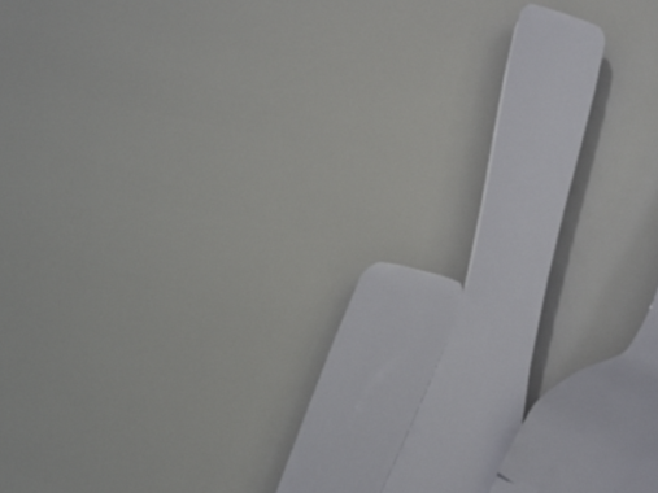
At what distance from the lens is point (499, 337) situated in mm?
346

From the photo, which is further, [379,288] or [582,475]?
[379,288]

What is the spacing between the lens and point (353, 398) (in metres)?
0.33

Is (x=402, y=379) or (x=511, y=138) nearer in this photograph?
(x=402, y=379)

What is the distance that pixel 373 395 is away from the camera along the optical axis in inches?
13.02

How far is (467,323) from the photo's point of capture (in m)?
0.35

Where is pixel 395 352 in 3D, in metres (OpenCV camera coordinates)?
(0.007, 0.012, 0.338)

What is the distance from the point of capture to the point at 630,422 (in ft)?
1.10

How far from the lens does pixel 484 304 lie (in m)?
0.35

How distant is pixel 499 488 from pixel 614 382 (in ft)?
0.07

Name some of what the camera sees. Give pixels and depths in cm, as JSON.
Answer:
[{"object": "white fork", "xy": [633, 488], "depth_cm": 32.9}]

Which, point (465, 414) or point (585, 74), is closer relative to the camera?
point (465, 414)

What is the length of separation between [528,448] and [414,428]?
0.01m

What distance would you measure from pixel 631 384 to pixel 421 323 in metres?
0.03

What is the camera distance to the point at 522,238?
0.36 meters

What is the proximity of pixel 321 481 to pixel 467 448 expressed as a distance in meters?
0.02

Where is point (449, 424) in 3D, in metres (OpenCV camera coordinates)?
(0.013, 0.019, 0.330)

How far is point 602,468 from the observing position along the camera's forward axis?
0.33 metres
